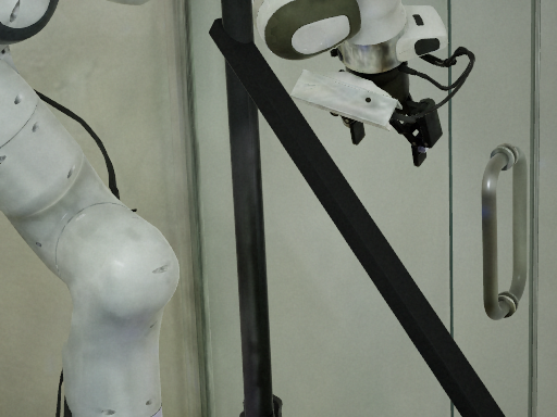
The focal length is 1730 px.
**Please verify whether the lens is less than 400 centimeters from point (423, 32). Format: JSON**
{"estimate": true}

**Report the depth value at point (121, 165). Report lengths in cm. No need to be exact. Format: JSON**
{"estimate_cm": 292}

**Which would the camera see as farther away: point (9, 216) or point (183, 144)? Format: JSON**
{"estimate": "point (183, 144)"}

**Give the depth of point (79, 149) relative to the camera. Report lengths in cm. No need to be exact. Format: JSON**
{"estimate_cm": 185}

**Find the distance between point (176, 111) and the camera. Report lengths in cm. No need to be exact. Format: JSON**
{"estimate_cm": 298}

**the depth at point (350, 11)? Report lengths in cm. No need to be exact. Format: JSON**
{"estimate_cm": 196}

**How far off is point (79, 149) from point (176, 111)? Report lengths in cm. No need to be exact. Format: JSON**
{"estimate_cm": 113}

